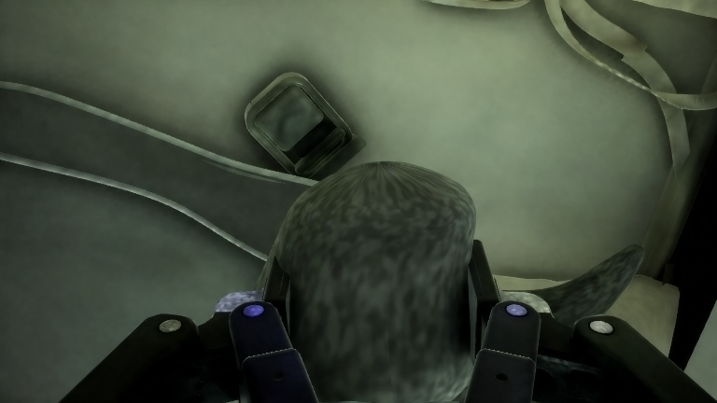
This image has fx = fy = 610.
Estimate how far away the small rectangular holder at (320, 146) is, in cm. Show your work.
True span ≈ 5.5 cm
Edge pixels: (263, 90), (338, 169)
Apparent span = √((338 − 263)² + (169 − 90)²) = 109 px
Distance from the camera = focal length × true span / apparent span = 610 × 5.5 / 109 = 30.8 cm
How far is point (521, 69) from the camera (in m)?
0.34
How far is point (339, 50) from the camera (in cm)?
31.3
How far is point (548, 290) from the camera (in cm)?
21.6
